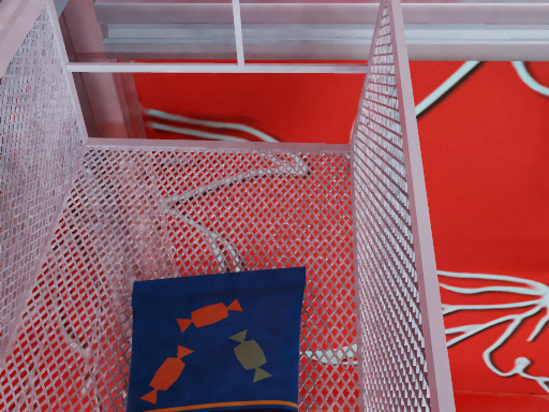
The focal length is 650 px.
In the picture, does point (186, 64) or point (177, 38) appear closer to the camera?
point (186, 64)

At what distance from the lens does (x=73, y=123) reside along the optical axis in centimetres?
28.3

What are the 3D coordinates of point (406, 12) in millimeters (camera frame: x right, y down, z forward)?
(58, -85, 285)

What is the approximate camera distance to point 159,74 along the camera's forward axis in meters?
0.355

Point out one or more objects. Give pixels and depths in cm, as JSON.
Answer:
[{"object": "white wire basket", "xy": [382, 150], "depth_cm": 22.0}]

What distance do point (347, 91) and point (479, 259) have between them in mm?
177

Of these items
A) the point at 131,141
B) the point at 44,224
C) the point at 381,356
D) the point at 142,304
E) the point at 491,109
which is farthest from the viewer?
the point at 491,109

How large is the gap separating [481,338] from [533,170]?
0.188 m

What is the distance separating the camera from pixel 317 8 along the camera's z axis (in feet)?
0.937

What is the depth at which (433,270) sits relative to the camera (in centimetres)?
14.3

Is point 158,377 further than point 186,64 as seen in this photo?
No

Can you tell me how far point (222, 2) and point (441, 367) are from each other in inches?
8.19

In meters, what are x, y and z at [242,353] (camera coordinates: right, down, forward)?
(-0.010, 0.047, 0.208)

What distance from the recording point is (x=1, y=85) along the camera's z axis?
0.709 ft

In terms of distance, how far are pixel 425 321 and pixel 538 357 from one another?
458 millimetres

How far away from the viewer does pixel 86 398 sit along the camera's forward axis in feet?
1.329

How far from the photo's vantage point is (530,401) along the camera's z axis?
575 millimetres

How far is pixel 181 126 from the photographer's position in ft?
1.251
